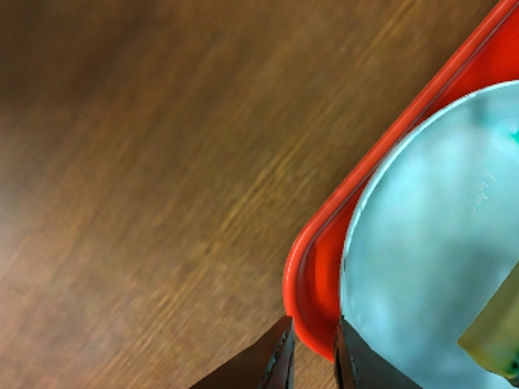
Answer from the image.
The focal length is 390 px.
### Given the gripper's current pointing direction, how far ahead of the fingertips is the point at x=300, y=317, in inches? No need to be exact. Format: JSON
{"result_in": 1}

